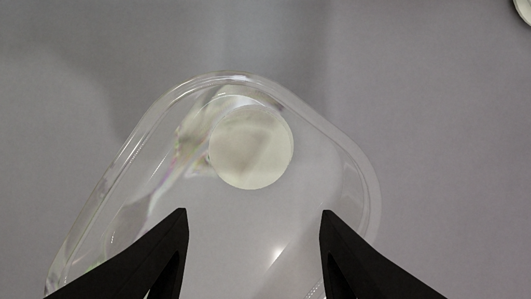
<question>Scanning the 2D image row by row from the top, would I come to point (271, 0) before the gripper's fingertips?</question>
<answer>Yes</answer>
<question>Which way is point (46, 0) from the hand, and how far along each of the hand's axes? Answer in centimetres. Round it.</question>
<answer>Left by 10 centimeters, up by 7 centimeters, forward by 8 centimeters</answer>
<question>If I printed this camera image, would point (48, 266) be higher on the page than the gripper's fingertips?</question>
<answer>No</answer>
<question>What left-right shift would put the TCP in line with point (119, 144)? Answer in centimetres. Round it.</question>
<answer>Left by 7 centimeters</answer>
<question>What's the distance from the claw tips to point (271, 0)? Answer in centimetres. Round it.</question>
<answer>10 centimeters</answer>
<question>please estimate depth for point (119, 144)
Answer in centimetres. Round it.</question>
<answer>16 centimeters</answer>
